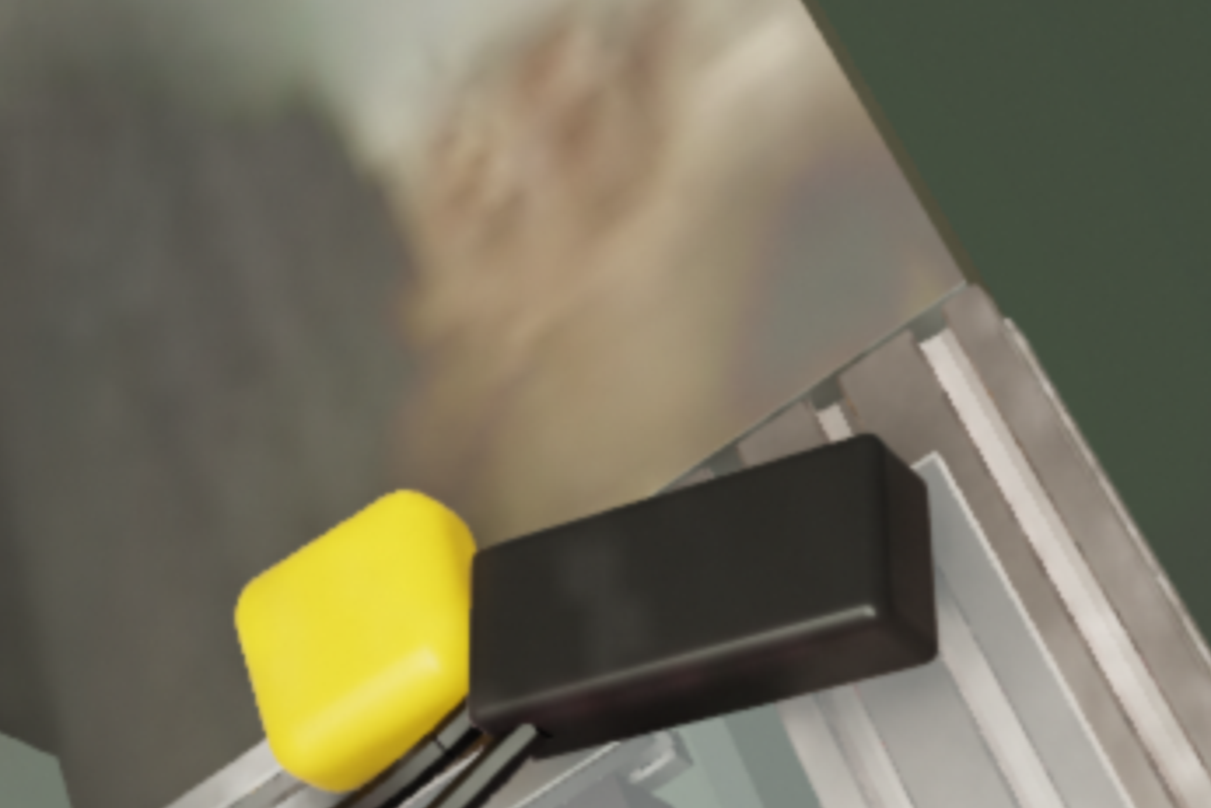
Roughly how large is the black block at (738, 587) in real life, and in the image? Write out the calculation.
True size ≈ 11.2 cm
Opposite edges: (469, 655), (930, 540)
Size in the image = √((930 - 469)² + (655 - 540)²) = 475 px
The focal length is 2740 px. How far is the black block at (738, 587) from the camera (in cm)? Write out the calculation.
Distance = focal length × true size / size in the image = 2740 × 11.2 / 475 = 64.6 cm
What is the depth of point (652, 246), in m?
0.715
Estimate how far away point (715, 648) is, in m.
0.608
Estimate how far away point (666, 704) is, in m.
0.629
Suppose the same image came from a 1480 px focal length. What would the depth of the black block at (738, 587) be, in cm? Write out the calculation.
Distance = focal length × true size / size in the image = 1480 × 11.2 / 475 = 34.9 cm
